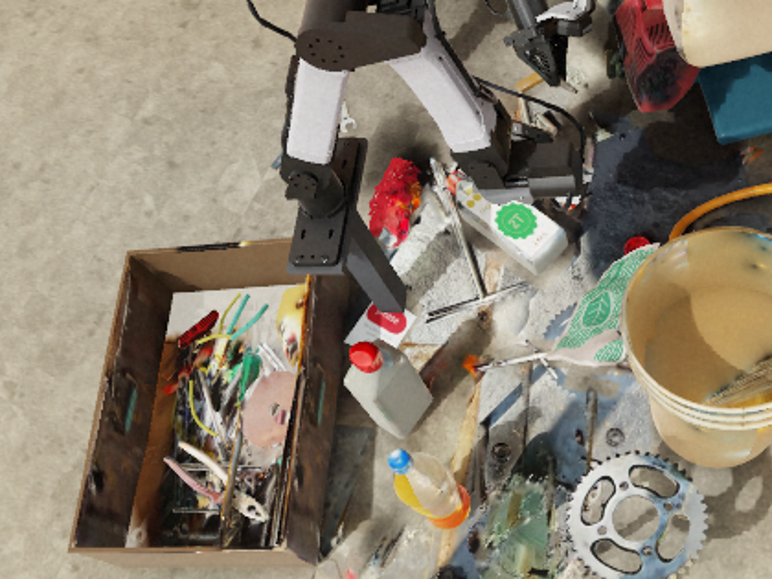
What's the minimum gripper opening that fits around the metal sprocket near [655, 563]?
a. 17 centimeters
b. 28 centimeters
a

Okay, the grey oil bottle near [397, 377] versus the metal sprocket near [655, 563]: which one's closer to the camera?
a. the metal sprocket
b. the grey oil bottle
a

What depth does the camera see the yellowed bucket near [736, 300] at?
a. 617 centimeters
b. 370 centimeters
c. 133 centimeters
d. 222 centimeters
c

